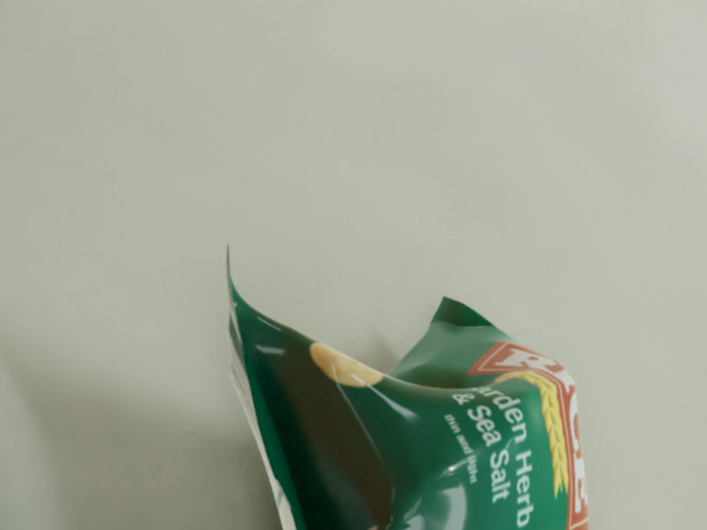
> Which is further into the scene, pixel (312, 1) or pixel (482, 392)? Tell me briefly.
Pixel (312, 1) is more distant.
> Quick one: depth of pixel (311, 22)? Tell me briefly.
Somewhere near 46.4 cm.
> Checking: how far is pixel (311, 22) from pixel (482, 392)? Tell me briefly.
Best guess: 33.9 cm.
